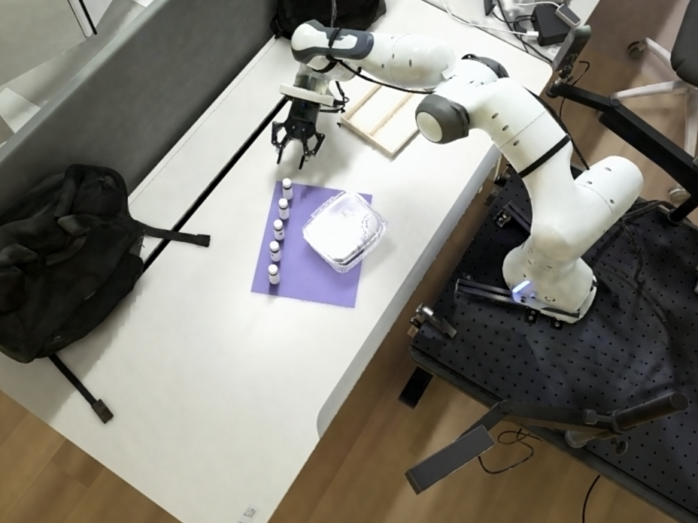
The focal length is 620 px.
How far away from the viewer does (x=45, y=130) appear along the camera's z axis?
125.6cm

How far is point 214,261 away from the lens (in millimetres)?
1564

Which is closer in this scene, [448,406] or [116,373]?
[116,373]

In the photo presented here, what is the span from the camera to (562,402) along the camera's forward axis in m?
1.396

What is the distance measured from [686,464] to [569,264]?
51.7 cm

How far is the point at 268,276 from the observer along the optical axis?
5.093ft

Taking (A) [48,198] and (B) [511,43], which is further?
(B) [511,43]

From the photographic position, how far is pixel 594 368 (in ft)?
4.690

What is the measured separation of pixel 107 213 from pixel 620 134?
121.3 cm

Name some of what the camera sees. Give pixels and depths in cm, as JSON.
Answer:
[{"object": "black box", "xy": [550, 25], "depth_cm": 187.7}, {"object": "black bag", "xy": [34, 273], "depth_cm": 120.8}, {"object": "clear plastic container", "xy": [345, 219], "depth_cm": 155.6}]

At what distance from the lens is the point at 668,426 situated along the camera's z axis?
138.5 centimetres

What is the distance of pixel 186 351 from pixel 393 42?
0.842m

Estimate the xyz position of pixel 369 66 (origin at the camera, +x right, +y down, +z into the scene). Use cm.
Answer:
(4.4, -41.5, 131.9)

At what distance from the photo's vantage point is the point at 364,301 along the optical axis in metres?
1.541

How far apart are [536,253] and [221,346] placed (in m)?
0.756

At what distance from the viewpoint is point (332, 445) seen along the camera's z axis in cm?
209.5

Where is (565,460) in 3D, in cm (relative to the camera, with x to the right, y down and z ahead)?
(74.0, 68.1, 211.3)

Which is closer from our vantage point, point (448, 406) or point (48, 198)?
point (48, 198)
